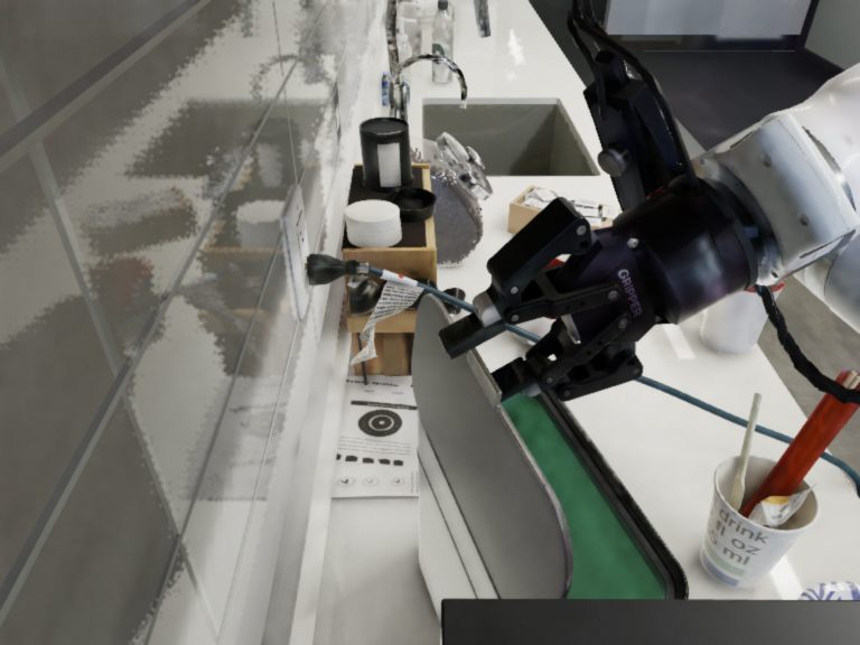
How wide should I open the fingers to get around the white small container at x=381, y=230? 62 millimeters
